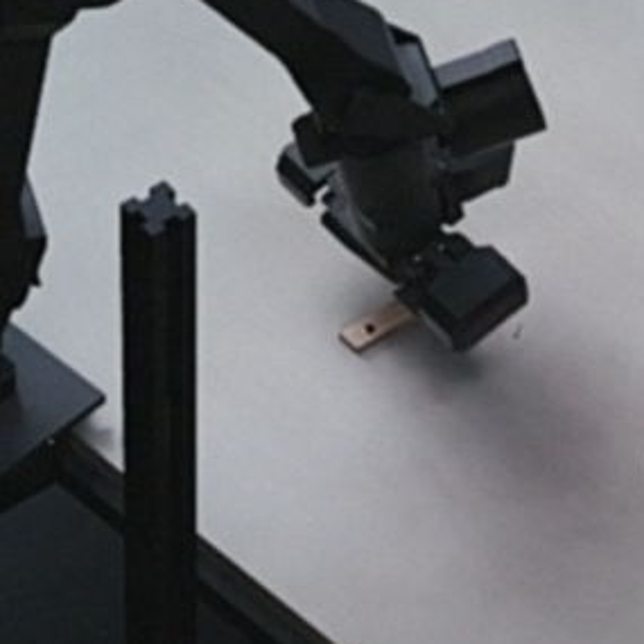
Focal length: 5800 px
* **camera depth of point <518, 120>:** 3.53 metres.
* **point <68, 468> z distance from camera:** 3.64 metres.
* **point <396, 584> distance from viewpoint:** 3.56 metres.
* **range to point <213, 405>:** 3.65 metres.
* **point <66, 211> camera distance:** 3.76 metres.
